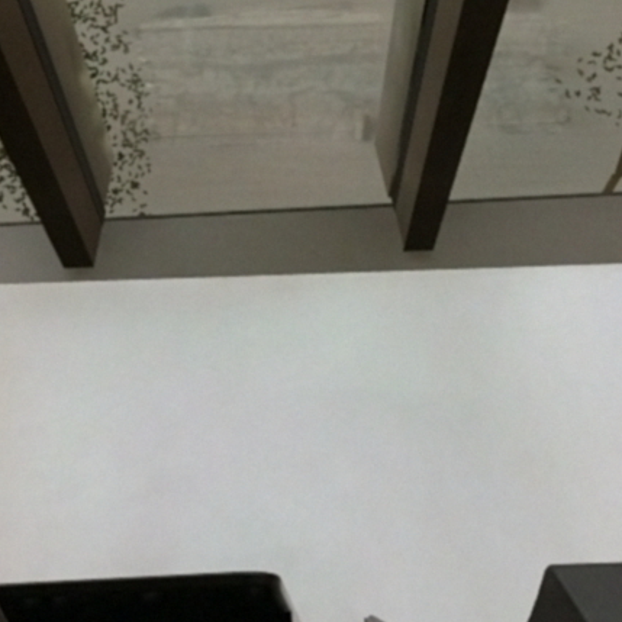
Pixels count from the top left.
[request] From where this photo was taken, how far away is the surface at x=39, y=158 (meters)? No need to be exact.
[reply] 0.96 meters
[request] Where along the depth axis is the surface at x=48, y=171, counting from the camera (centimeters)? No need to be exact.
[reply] 99 centimeters
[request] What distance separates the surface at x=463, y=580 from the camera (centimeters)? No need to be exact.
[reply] 30 centimeters
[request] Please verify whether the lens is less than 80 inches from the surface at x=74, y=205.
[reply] Yes
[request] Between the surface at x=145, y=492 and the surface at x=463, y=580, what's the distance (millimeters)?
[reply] 171 millimeters
